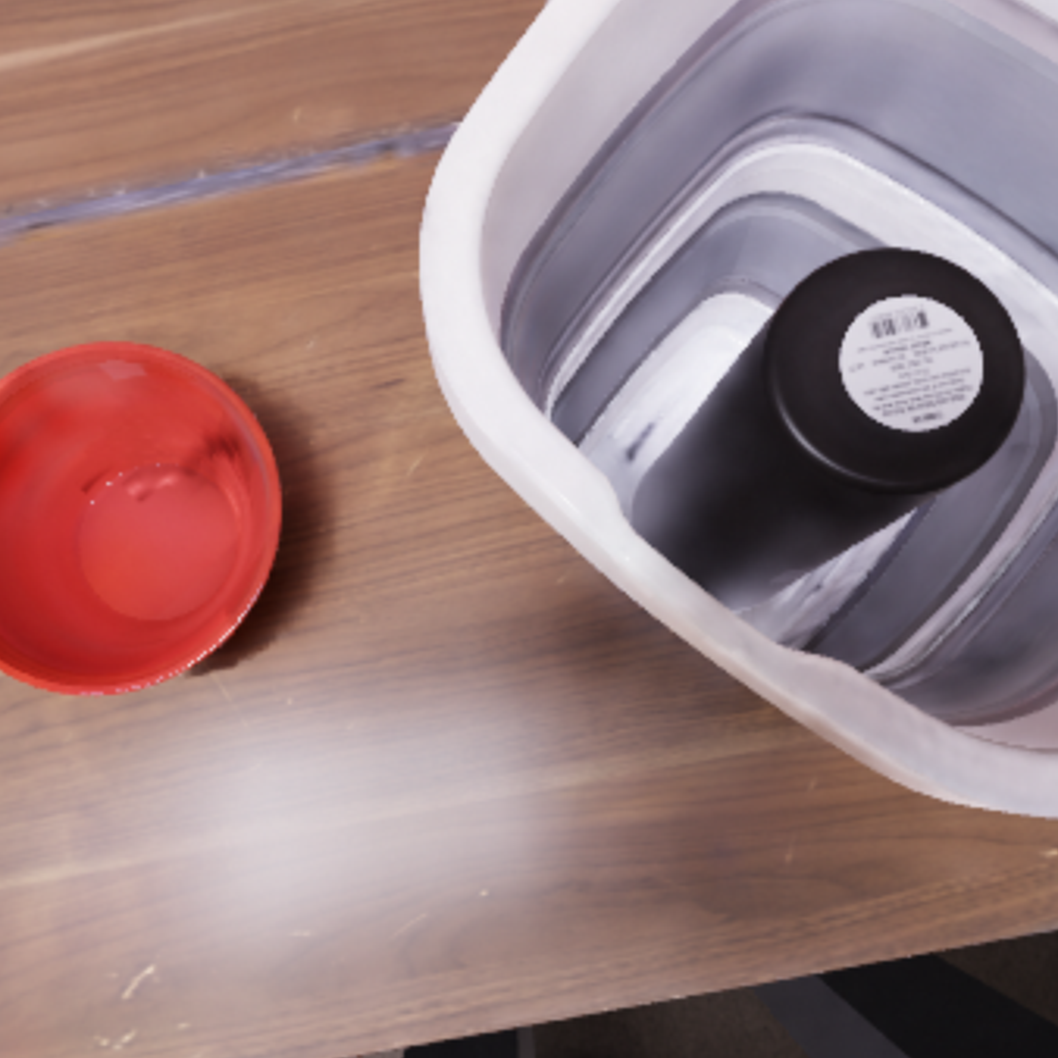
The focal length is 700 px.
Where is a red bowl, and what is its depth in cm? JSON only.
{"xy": [104, 464], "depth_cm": 36.1}
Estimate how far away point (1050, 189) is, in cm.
23.9
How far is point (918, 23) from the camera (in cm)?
22.5
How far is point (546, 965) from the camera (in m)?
0.34
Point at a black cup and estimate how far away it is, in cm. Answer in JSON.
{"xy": [909, 414], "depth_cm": 18.8}
